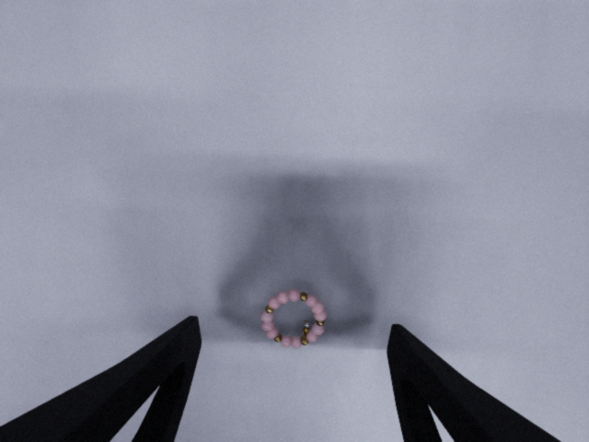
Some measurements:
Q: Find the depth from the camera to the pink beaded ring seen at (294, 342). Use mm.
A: 117
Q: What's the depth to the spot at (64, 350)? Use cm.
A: 12.9
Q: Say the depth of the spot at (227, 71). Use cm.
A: 9.0
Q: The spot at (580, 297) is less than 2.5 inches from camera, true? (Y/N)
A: N
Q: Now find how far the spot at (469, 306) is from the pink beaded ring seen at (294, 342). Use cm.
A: 7.0
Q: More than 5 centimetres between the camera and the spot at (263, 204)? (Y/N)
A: Y
